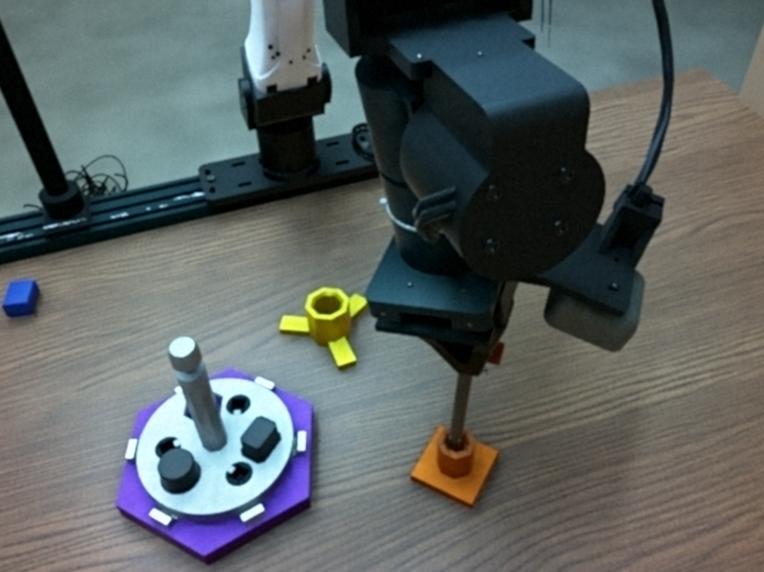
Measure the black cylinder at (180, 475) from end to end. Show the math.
Physical span ≈ 3.1 cm
Endpoints: (169, 450), (188, 491)
Apparent span = sqrt((188 - 169)^2 + (491 - 450)^2) = 45 px
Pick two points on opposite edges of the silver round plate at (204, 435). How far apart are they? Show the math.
Physical span ≈ 11.6 cm
Endpoints: (193, 521), (238, 379)
Apparent span = sqrt((238 - 193)^2 + (521 - 379)^2) = 149 px
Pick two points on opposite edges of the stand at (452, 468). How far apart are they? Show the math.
Physical span ≈ 5.1 cm
Endpoints: (440, 494), (471, 432)
Apparent span = sqrt((471 - 440)^2 + (494 - 432)^2) = 69 px
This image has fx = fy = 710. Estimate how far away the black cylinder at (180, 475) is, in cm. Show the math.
Depth = focal length * physical span / apparent span = 710 * 3.1 / 45 = 48.9 cm
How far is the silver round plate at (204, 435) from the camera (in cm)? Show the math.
Depth = focal length * physical span / apparent span = 710 * 11.6 / 149 = 55.3 cm
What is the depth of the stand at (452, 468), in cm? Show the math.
Depth = focal length * physical span / apparent span = 710 * 5.1 / 69 = 52.5 cm
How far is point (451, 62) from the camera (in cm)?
25.3
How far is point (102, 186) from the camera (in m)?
2.069
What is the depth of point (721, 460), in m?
0.526
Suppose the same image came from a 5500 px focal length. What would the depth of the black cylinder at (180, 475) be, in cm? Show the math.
Depth = focal length * physical span / apparent span = 5500 * 3.1 / 45 = 378.9 cm
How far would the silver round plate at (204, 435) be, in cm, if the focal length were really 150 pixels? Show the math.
Depth = focal length * physical span / apparent span = 150 * 11.6 / 149 = 11.7 cm
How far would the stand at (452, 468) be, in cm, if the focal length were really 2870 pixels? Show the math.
Depth = focal length * physical span / apparent span = 2870 * 5.1 / 69 = 212.1 cm
